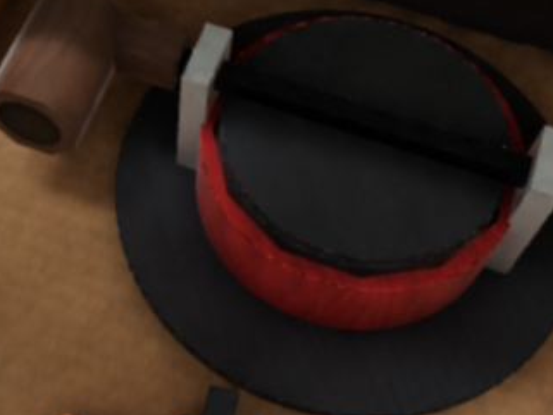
Estimate how far from the lens the hat at (316, 274) is.
0.246 metres
For the log: distance between the hat at (316, 274) and the pipe at (90, 23)?
0.081 metres
Report the depth value at the pipe at (90, 23).
0.248 metres
The point at (545, 18) farther than the point at (383, 148) by?
0.051 metres
